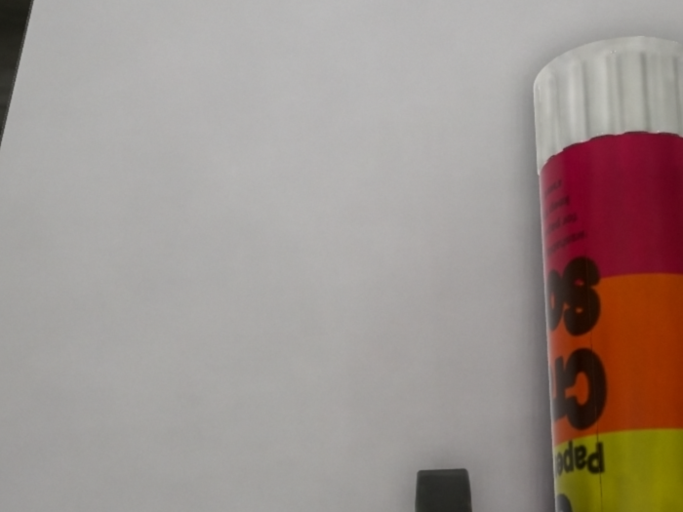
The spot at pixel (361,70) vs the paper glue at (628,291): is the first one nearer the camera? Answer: No
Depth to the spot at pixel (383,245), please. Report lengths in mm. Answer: Somewhere near 206 millimetres.
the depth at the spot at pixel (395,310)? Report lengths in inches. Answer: 7.9 inches.
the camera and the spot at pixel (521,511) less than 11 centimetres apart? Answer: No
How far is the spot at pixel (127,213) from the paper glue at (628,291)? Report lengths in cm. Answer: Roughly 9.4 centimetres.
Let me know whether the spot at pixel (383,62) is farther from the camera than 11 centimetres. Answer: Yes
